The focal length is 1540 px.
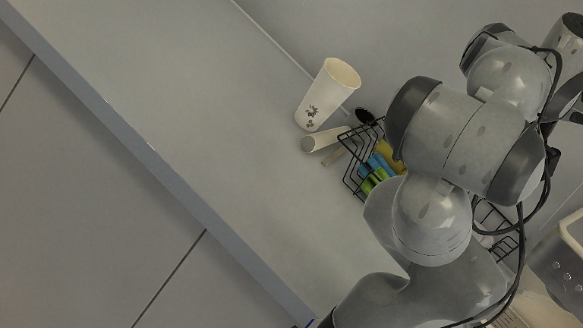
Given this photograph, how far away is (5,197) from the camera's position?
2.93 metres

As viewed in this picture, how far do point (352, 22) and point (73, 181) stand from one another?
66.2cm

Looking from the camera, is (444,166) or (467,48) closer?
(444,166)

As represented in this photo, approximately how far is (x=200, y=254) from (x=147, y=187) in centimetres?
15.3

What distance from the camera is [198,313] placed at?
2.77 m

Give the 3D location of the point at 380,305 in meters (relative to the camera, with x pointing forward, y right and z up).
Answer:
(2.300, 0.133, -0.211)

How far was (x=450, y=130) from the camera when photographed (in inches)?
77.05

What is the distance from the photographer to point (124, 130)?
270.7 centimetres

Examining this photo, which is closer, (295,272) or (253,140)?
(295,272)

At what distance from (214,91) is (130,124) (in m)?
0.28

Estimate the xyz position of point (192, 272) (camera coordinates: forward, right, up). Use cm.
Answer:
(275.2, -17.7, -19.3)

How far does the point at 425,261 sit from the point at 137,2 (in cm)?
109.5

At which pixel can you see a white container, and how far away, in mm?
(317,111), 2979 mm

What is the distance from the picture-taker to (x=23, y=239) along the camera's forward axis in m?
2.93

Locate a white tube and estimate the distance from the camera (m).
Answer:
(314, 141), 2.938 m

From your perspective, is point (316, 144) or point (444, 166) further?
point (316, 144)

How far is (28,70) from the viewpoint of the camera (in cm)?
282.3

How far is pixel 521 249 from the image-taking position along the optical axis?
210.7 cm

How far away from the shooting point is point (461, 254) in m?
2.23
